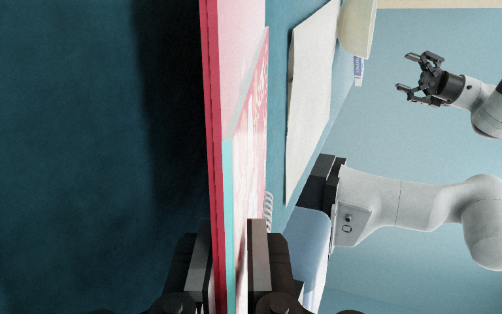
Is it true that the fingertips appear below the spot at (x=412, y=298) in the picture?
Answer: no
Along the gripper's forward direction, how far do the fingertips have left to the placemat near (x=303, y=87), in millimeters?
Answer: 336
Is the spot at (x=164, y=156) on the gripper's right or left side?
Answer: left
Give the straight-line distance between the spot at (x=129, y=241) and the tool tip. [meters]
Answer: 0.059
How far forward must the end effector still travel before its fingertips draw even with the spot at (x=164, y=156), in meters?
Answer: 0.062
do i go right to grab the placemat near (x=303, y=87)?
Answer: yes
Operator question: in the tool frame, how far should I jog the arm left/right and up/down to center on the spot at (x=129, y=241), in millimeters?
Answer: 48 left, 19 down
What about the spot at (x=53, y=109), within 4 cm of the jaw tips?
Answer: no
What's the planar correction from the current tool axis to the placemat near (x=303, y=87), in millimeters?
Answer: 69 right, 36 down
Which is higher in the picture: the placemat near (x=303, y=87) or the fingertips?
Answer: the placemat near (x=303, y=87)
